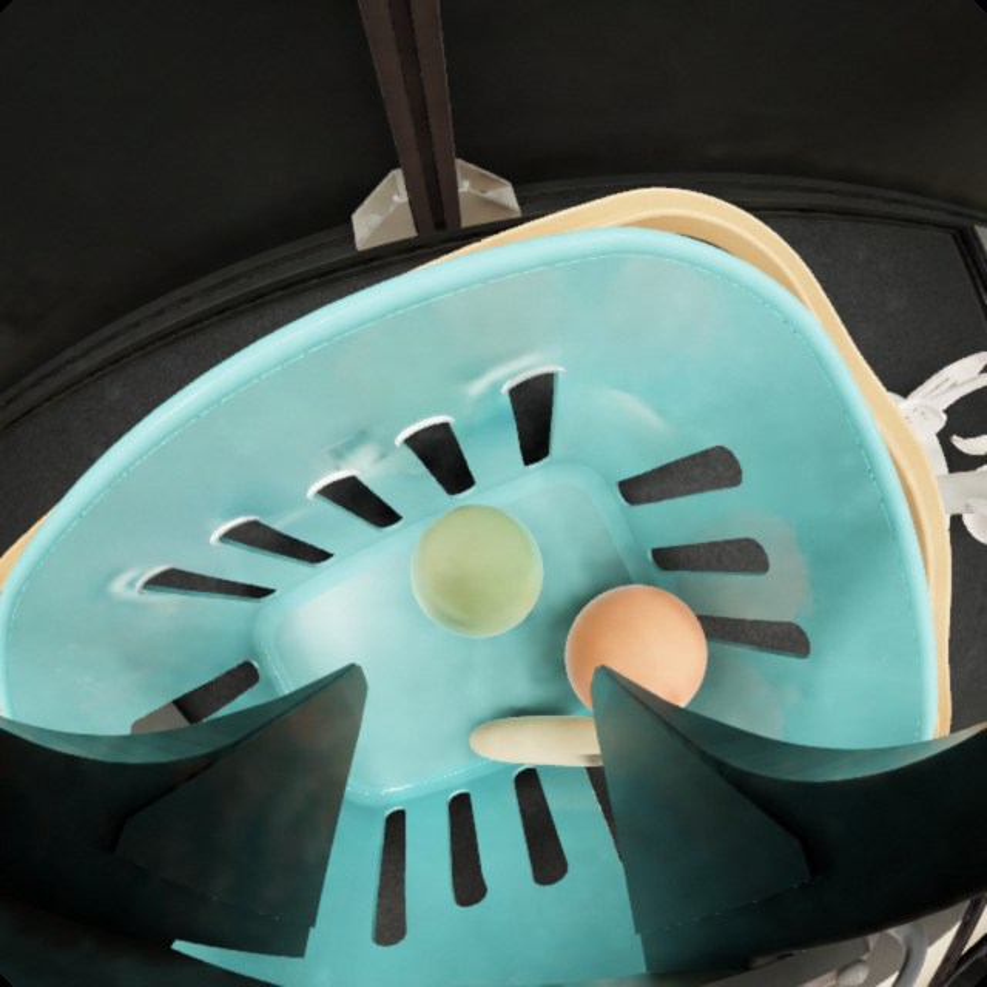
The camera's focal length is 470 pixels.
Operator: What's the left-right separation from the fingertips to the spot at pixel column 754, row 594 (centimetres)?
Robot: Close to 8.8 centimetres to the right.
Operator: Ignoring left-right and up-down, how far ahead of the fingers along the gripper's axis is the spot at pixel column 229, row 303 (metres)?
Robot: Something like 0.140 metres.
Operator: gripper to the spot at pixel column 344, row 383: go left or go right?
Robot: From what I can see, left.
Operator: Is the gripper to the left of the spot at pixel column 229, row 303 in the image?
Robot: no
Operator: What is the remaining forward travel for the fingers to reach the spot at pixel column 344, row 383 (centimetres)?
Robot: Approximately 1.9 centimetres.
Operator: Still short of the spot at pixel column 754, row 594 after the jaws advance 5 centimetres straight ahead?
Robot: no
